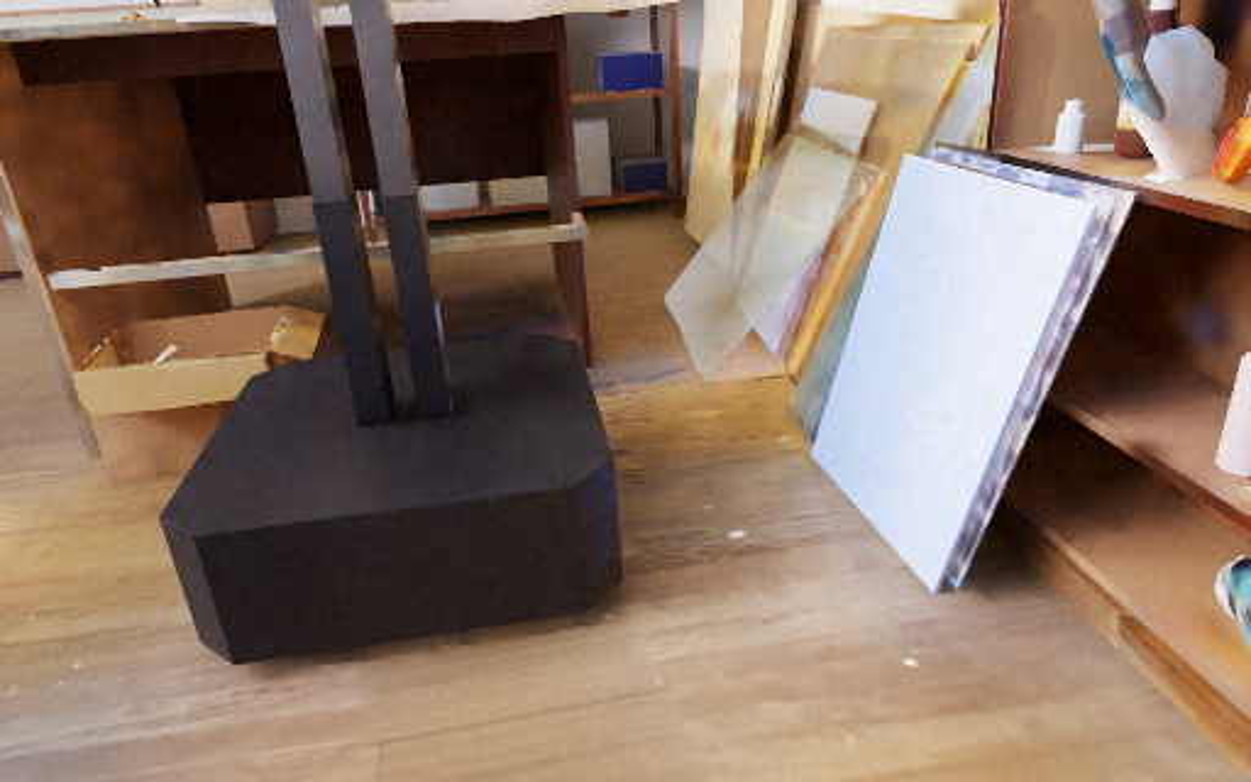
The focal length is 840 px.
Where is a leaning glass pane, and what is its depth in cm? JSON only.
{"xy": [753, 262], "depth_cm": 210.7}
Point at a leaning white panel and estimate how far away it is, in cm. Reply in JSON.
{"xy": [893, 406], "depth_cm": 138.0}
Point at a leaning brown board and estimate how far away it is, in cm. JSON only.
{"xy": [890, 32], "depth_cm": 195.3}
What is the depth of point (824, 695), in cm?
105.9
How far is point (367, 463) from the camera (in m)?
1.198
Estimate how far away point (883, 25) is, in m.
1.997
